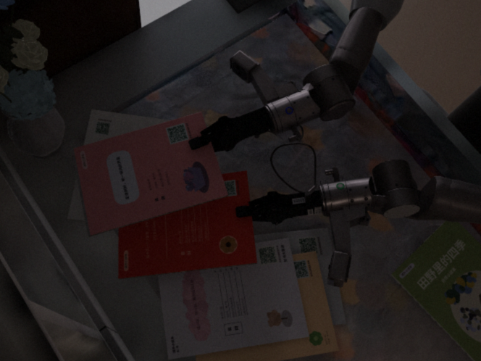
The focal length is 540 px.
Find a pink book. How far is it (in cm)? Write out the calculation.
Position in the image: (165, 170)
Opposite edges: (81, 192), (215, 153)
Apparent size = sqrt((215 - 81)^2 + (192 - 153)^2) = 140 px
Actual size: about 23.9 cm
Distance = focal length * actual size / apparent size = 540 * 23.9 / 140 = 92.2 cm
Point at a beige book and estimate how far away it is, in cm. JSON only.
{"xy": [303, 346], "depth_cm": 90.7}
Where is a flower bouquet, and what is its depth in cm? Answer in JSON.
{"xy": [18, 89], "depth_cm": 81.6}
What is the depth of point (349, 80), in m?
0.996
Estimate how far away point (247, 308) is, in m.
0.922
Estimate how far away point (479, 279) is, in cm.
97.8
